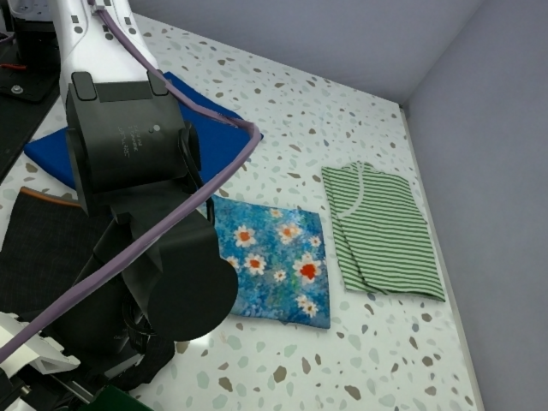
Between the point at (284,154) and the point at (35,350), the more distant from the lens is the point at (284,154).
A string stretched from the point at (217,88) to the point at (157,220) would measure 604 millimeters.
From the camera's viewpoint, the farther of the point at (227,163) and the point at (217,88) is the point at (217,88).
The point at (23,372) sits 240 millimeters from the camera.
The point at (227,163) and the point at (284,154) sit about 126 millimeters from each other.
